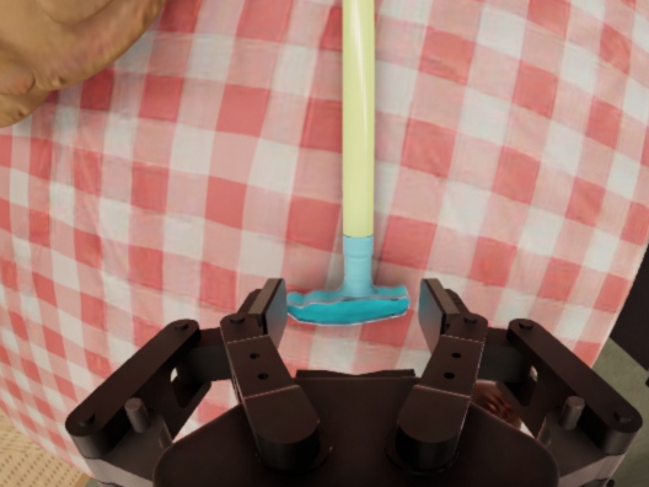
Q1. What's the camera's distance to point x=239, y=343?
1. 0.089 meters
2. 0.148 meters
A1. 1. 0.089 meters

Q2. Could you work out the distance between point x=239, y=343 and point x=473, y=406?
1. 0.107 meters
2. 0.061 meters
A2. 2. 0.061 meters

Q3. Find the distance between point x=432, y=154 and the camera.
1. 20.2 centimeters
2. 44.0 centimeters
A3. 1. 20.2 centimeters

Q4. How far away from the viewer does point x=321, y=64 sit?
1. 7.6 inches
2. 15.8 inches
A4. 1. 7.6 inches

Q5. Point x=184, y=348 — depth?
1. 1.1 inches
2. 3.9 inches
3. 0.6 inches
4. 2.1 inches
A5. 2. 3.9 inches

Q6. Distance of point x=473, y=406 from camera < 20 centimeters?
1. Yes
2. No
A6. 1. Yes

